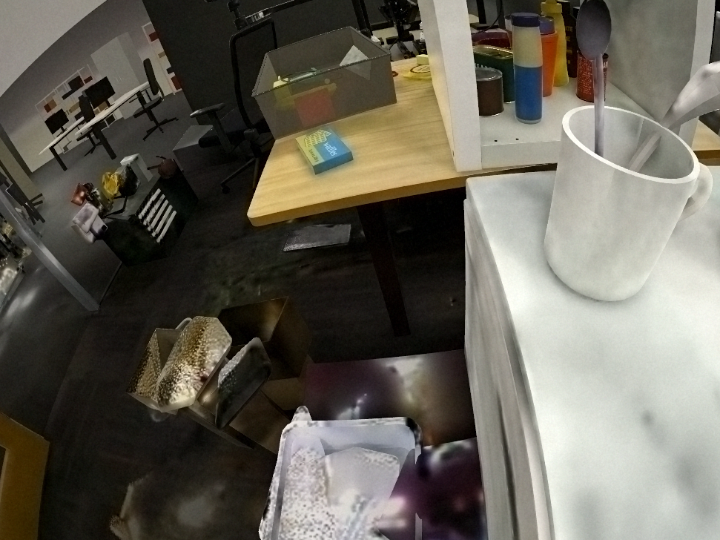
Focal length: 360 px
Operator: how far the transparent container @ (314, 93) from pixel (385, 338)
Robot: about 93.3 centimetres
Operator: Measure how far the white mug @ (609, 252) and the light gray utensil @ (706, 90) are from each other.
Robot: about 9.5 centimetres
Operator: Tell me if the transparent container @ (314, 93) is nearer to the camera than 36 centimetres. Write 1 for yes and 0 for no.
Robot: 0
Operator: What's the depth of the white mug @ (609, 252) in this frame?
Robot: about 13.5 centimetres
